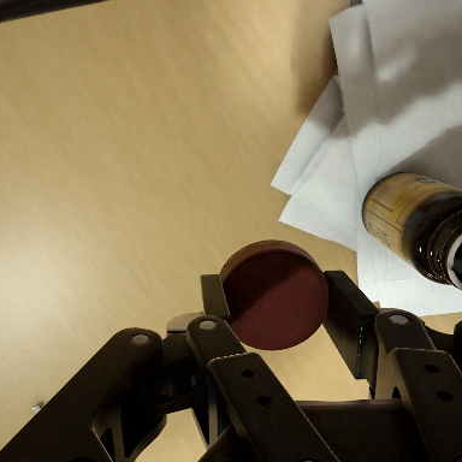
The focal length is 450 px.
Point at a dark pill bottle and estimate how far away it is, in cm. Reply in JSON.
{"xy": [454, 238], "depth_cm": 19.7}
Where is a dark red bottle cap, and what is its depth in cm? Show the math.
Location: (289, 279)
Edge pixels: (265, 240), (288, 347)
Apparent span = sqrt((288 - 265)^2 + (347 - 240)^2) = 109 px
Physical span: about 4.1 cm
Depth = focal length * physical span / apparent span = 450 * 4.1 / 109 = 16.9 cm
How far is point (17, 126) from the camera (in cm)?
27.8
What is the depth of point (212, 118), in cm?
27.6
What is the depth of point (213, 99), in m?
0.272
